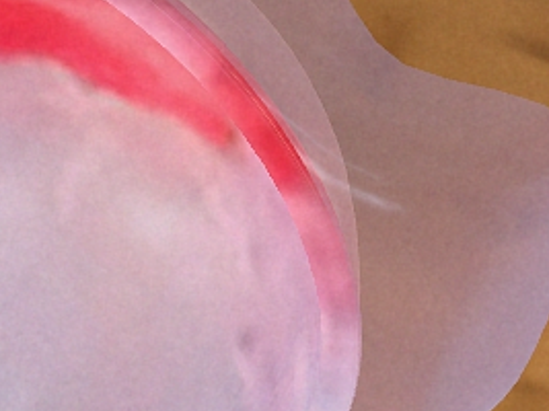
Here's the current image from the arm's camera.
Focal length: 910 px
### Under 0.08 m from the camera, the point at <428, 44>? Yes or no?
no

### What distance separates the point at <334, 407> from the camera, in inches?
5.9 in

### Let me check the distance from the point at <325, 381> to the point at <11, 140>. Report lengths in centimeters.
10.4 cm

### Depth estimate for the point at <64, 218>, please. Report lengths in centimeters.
22.1 cm

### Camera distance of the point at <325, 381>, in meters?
0.149 m

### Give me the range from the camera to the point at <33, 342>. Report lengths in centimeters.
21.6 cm

